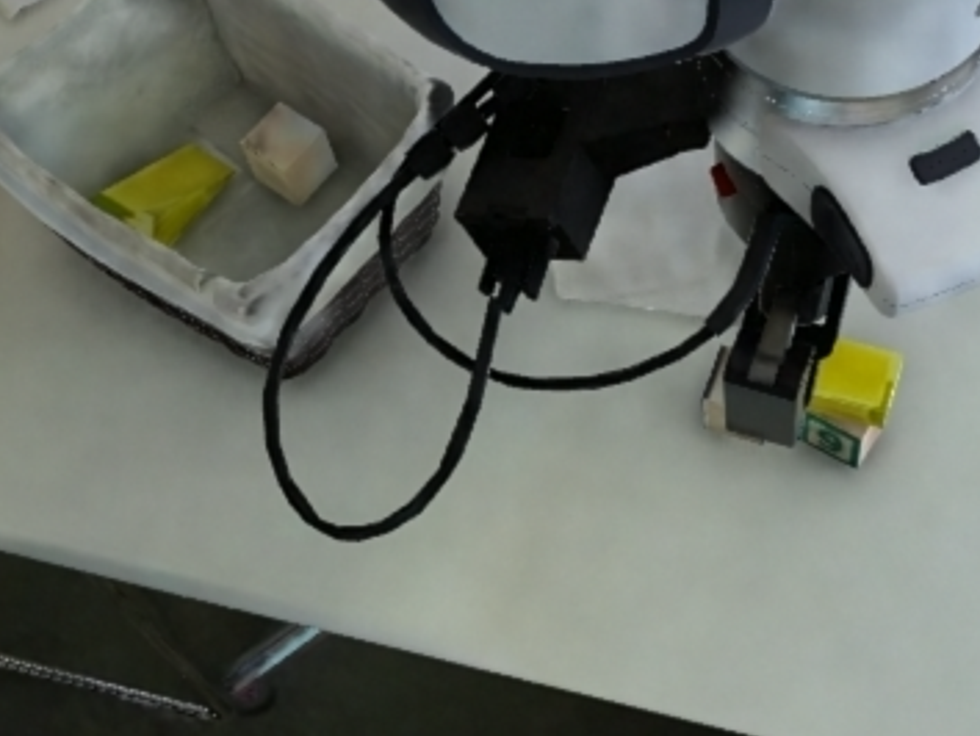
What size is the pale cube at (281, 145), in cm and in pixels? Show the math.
Physical size ≈ 3.8 cm
Opposite edges: (260, 124), (320, 185)
Apparent size = √((320 - 260)² + (185 - 124)²) = 86 px
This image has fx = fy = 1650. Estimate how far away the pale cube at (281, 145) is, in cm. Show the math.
Depth = focal length · physical size / apparent size = 1650 · 3.8 / 86 = 72.9 cm
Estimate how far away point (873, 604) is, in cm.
70.1
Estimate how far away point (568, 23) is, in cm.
41.2
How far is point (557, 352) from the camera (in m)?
0.754
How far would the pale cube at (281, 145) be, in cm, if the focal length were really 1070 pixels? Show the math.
Depth = focal length · physical size / apparent size = 1070 · 3.8 / 86 = 47.3 cm
